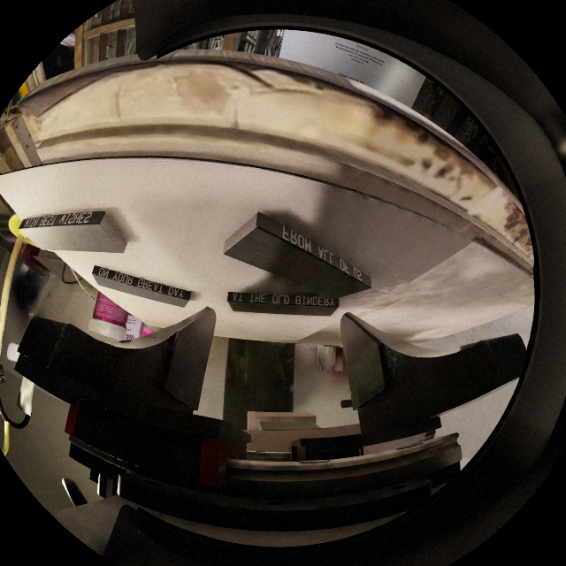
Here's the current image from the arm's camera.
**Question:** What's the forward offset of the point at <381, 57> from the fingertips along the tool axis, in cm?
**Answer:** around 28.9cm

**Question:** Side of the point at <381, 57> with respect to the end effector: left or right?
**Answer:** right

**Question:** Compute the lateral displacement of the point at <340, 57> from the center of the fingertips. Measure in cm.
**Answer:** 8.2cm to the right

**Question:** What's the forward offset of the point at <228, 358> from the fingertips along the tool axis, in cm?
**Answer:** around 9.1cm

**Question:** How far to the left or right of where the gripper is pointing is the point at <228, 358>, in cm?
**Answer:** 11.1cm to the left

